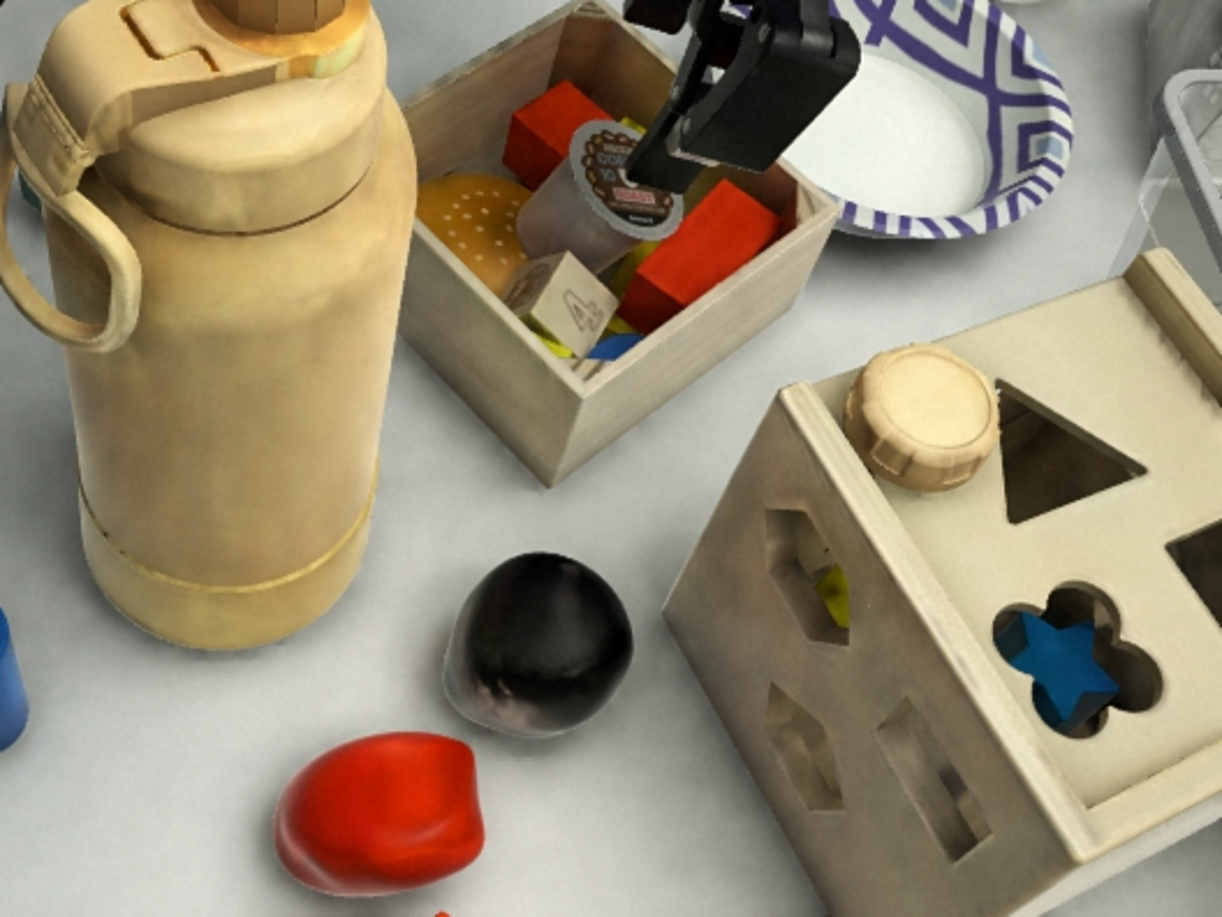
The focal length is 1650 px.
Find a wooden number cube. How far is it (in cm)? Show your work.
Position in the image: (538, 285)
Endpoints: (523, 263), (599, 340)
Apparent size = √((599 − 523)² + (340 − 263)²) = 108 px
True size ≈ 4.1 cm
Depth = focal length × true size ÷ apparent size = 1650 × 4.1 ÷ 108 = 62.6 cm
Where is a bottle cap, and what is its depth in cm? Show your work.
Position in the image: (931, 424)
Endpoints: (857, 375), (985, 461)
Apparent size = √((985 − 857)² + (461 − 375)²) = 154 px
True size ≈ 4.0 cm
Depth = focal length × true size ÷ apparent size = 1650 × 4.0 ÷ 154 = 42.9 cm
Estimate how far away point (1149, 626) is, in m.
0.432
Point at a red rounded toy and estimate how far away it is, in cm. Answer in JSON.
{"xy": [396, 839], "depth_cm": 46.0}
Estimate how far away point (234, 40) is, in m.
0.346
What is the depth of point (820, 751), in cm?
53.3
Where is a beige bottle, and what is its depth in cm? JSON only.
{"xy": [269, 436], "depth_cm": 42.1}
